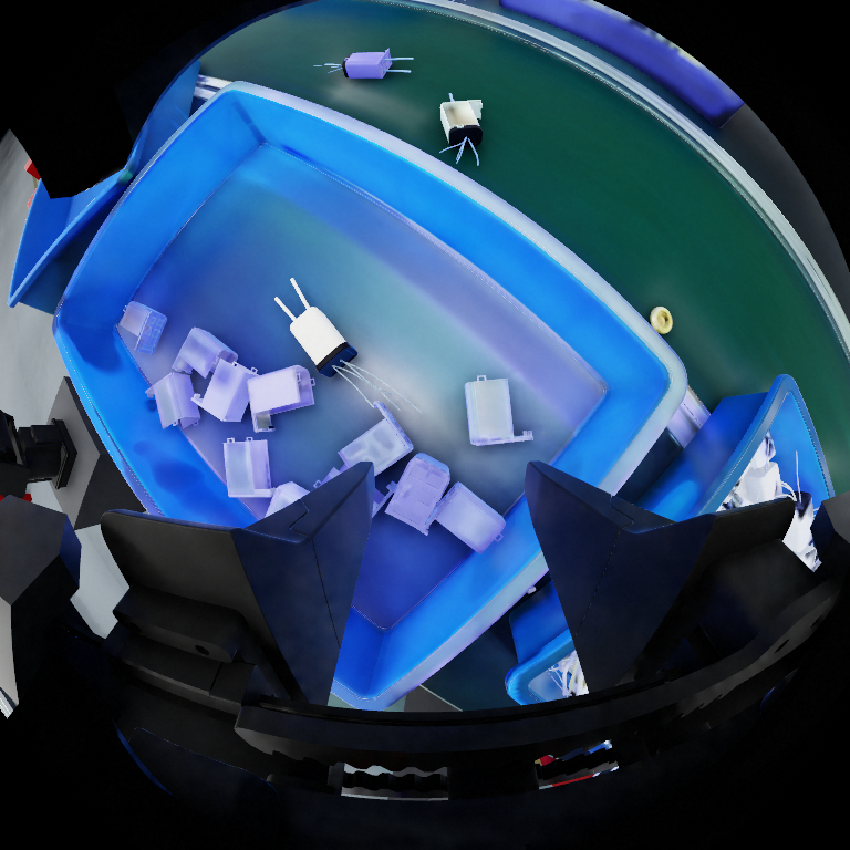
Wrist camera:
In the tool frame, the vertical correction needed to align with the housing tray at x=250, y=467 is 51 mm down.
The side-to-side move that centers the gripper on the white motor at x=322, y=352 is 74 mm left.
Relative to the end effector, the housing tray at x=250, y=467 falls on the left.
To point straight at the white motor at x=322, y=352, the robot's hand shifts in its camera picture up.
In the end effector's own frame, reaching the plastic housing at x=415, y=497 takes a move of 13 mm left, 56 mm down and 76 mm forward.
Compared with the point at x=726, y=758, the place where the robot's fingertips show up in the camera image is higher.
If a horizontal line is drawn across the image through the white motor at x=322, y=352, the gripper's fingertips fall below it.
